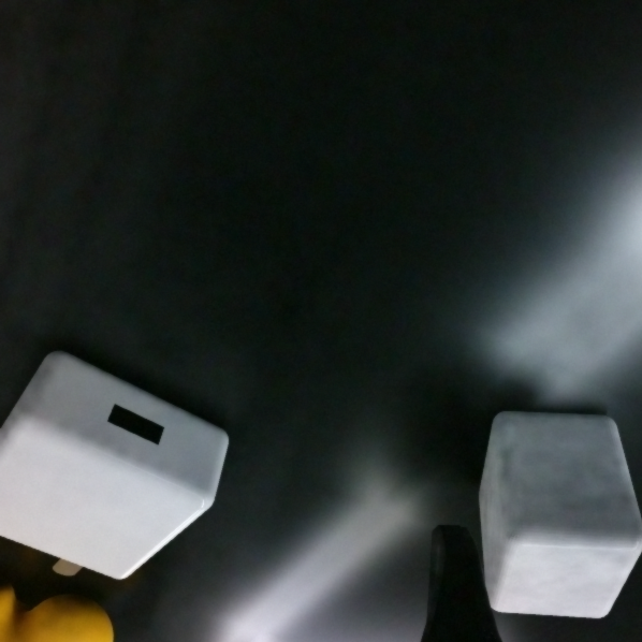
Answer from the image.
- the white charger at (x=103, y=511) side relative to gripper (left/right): Left.
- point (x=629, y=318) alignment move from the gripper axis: 1.3 cm to the right, then 3.7 cm up.
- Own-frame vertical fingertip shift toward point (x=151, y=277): Up.
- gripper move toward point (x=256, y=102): 5.9 cm to the left, then 7.7 cm up, then 1.8 cm forward.
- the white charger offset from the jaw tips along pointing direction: 3.9 cm.
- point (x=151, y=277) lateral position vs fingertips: 8.3 cm to the left.
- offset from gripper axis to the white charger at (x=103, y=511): 10.0 cm to the left, then 1.2 cm down.
